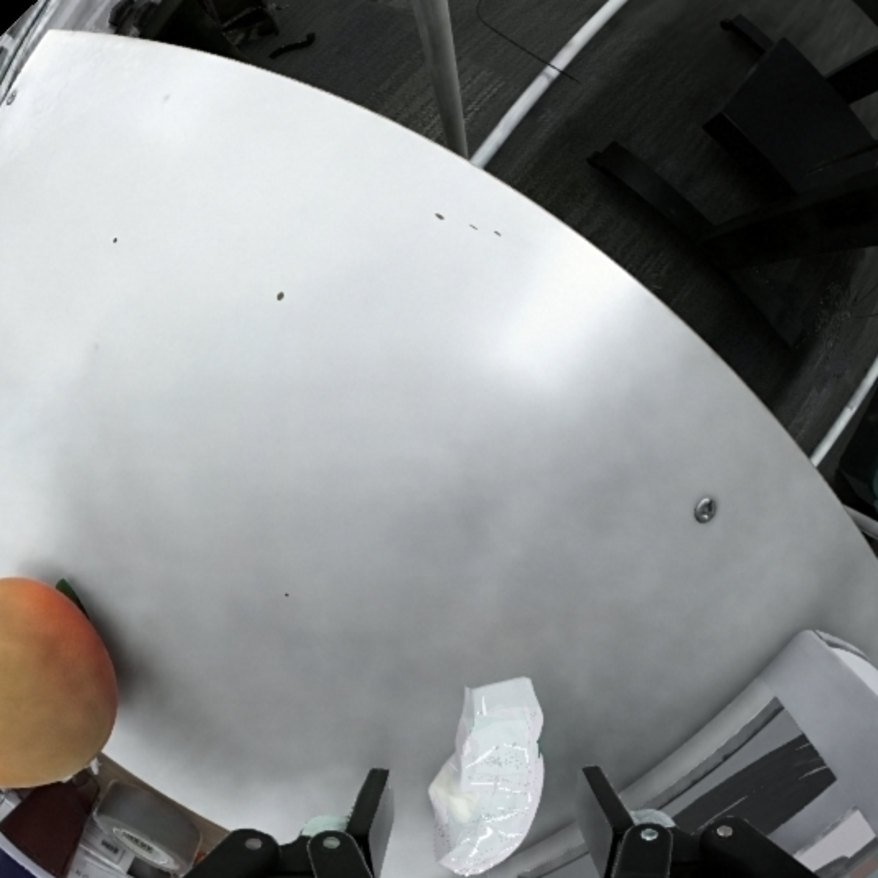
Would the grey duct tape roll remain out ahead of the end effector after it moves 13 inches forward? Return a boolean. false
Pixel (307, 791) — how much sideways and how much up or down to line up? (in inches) 2.8 to the left; 0.9 down
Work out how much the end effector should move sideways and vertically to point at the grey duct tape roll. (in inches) 11.0 to the left; 8.6 down
